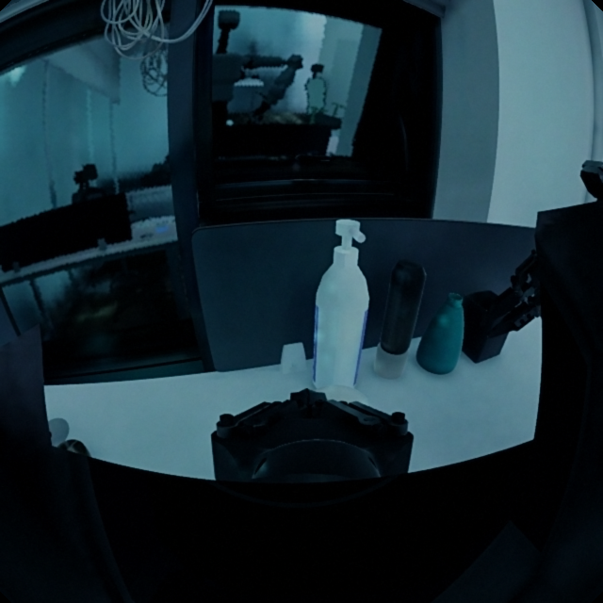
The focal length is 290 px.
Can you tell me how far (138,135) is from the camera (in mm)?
627

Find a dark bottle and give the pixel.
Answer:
(402, 307)

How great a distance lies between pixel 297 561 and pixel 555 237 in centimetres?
2.7

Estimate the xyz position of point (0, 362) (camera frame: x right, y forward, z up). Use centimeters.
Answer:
(-1.6, 0.9, -0.3)

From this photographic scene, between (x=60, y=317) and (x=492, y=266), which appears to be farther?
(x=60, y=317)

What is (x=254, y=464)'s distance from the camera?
9.6 centimetres

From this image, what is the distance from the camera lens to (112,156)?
62.7 cm

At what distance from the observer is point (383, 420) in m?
0.122

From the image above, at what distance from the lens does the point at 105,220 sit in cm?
70.3

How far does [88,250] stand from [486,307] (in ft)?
3.586

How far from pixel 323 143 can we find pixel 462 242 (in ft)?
2.294

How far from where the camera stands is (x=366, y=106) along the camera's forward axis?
87.7 centimetres

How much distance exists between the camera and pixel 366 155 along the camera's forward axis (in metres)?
1.014

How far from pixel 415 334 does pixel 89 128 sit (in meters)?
0.997

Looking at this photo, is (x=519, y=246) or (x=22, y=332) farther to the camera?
(x=22, y=332)

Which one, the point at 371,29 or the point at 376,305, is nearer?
the point at 376,305

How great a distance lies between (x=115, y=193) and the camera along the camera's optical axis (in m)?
0.680

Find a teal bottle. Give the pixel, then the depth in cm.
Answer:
(446,350), 44.0 cm

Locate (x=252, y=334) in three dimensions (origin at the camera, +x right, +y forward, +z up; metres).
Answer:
(-0.074, 0.433, -0.051)

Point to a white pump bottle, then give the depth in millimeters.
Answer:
(339, 355), 388 millimeters
